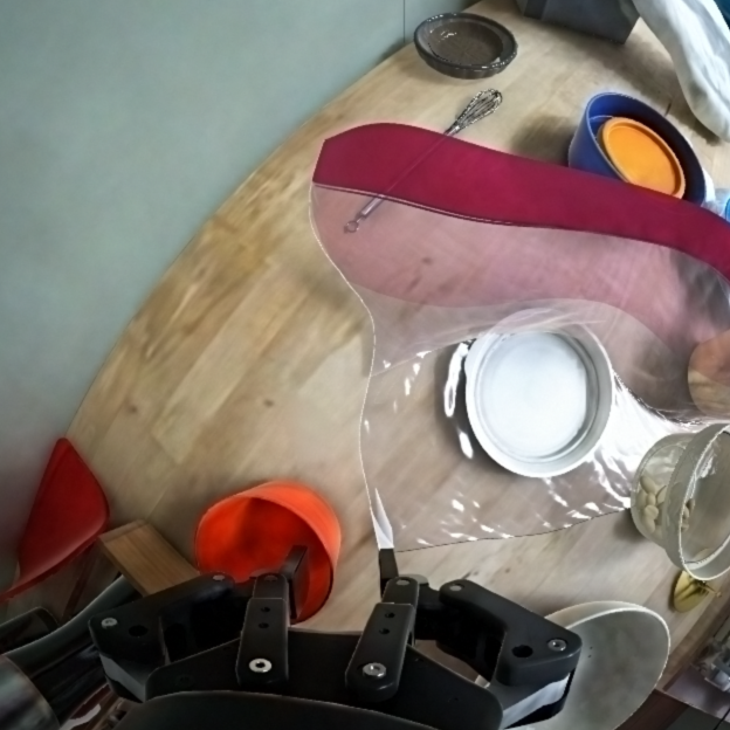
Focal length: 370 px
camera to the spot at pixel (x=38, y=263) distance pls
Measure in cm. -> 13.9 cm
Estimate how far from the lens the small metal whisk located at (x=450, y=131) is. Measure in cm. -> 22.1 cm
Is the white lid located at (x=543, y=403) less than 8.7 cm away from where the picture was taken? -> no
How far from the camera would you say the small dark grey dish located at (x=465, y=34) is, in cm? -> 22.9 cm
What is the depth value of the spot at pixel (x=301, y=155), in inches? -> 9.2 in
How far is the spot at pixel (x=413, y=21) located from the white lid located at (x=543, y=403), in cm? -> 36.1 cm
